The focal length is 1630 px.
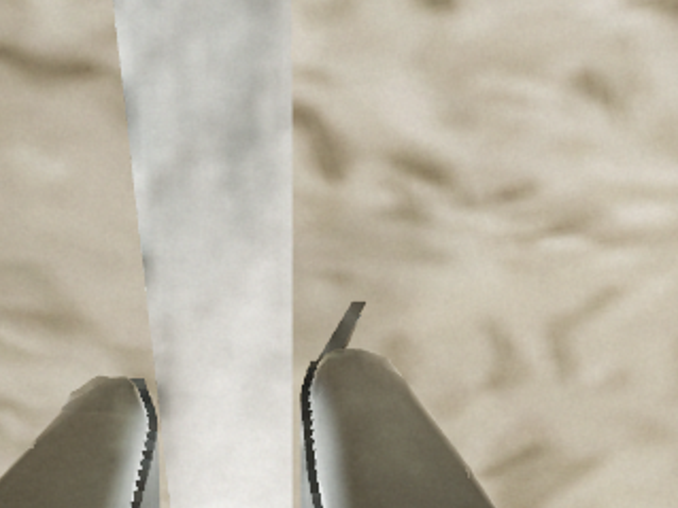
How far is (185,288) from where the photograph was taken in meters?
0.076

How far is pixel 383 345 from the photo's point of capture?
27.1 cm

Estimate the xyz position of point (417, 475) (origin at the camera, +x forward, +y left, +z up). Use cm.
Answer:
(6.8, -0.3, -0.9)

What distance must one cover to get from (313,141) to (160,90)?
17.2 cm

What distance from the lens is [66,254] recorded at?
27.2 centimetres

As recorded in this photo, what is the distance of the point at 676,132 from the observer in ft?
0.720

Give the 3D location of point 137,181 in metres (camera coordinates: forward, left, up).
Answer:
(0.070, 0.009, 0.003)

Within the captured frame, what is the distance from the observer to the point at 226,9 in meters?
0.063

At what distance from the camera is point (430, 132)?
0.753ft

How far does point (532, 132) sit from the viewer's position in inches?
8.88

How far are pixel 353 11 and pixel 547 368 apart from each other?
3.12 inches

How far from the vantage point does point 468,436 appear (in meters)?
0.286

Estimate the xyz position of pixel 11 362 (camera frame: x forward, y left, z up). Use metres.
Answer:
(0.303, 0.061, -0.020)

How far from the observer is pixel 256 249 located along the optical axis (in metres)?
0.074
